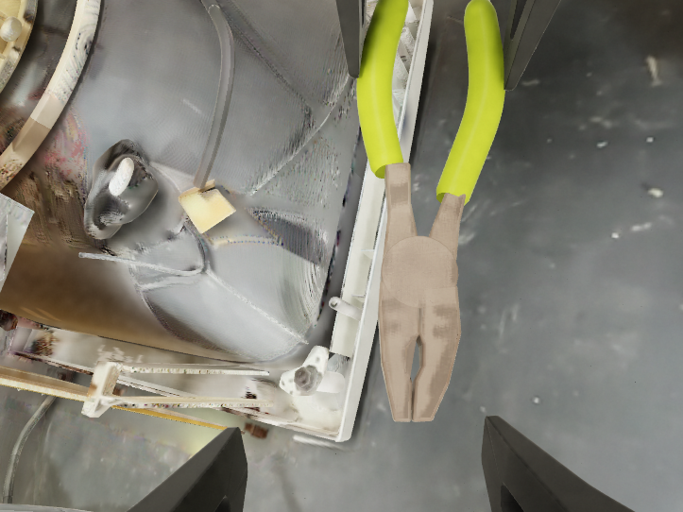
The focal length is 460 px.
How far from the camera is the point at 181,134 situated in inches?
8.41

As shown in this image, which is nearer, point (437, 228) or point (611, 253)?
point (437, 228)

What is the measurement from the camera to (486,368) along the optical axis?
0.238 m

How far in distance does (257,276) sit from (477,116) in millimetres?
123

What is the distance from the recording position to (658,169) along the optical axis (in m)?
0.231

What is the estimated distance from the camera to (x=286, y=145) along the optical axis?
0.235 metres

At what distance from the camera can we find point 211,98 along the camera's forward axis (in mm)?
220

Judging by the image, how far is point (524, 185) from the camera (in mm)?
265

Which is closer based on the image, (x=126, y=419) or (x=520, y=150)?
(x=520, y=150)

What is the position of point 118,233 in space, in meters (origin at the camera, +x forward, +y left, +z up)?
(0.211, 0.098, 0.009)

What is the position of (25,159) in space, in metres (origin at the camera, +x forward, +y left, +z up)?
(0.211, 0.137, 0.041)

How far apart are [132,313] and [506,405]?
19.3 cm

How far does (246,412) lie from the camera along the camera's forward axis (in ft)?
0.916

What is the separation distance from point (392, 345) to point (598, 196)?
0.175 metres

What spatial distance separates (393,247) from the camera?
14.0 centimetres

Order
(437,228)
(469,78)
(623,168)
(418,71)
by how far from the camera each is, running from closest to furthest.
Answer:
1. (437,228)
2. (469,78)
3. (623,168)
4. (418,71)

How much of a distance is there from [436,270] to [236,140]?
0.420 feet
